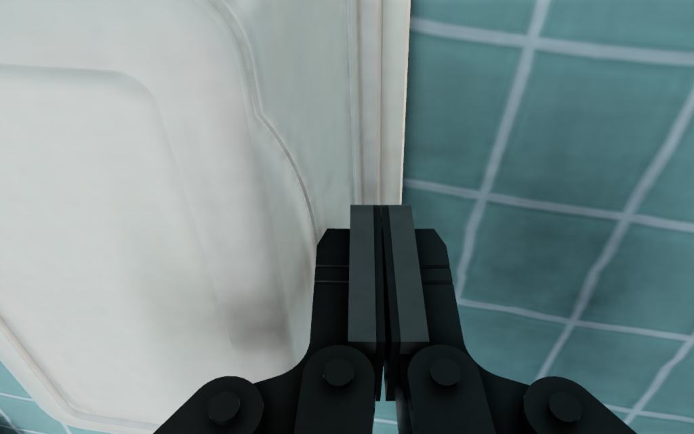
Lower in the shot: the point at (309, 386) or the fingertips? the point at (309, 386)
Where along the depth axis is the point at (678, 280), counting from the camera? 0.167 m
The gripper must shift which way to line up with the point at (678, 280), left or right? right
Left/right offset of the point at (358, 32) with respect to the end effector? left: 0.005 m
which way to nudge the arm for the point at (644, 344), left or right right
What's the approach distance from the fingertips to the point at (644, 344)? 0.019 m
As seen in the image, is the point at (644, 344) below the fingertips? yes
